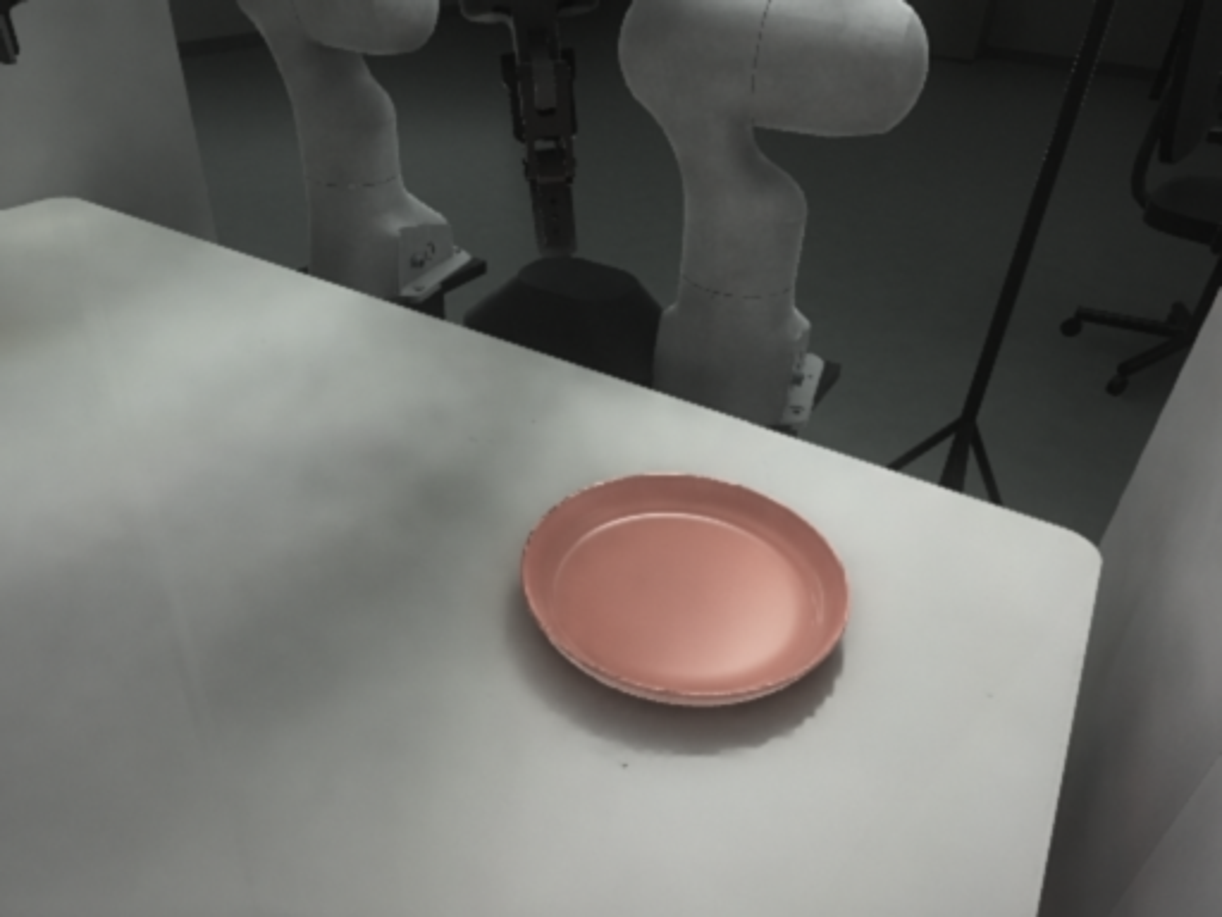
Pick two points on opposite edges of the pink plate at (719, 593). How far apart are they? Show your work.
Physical size: about 19.9 cm
Edges: (523, 588), (849, 588)
Size in the image = 849 - 523 = 326 px
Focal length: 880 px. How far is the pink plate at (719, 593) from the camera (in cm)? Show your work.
Distance from the camera = focal length * physical size / size in the image = 880 * 19.9 / 326 = 53.7 cm
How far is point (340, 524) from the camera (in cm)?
59.5
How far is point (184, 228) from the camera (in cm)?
128.1
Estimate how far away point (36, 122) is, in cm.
105.3
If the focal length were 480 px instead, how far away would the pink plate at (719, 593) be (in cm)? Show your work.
Distance from the camera = focal length * physical size / size in the image = 480 * 19.9 / 326 = 29.3 cm
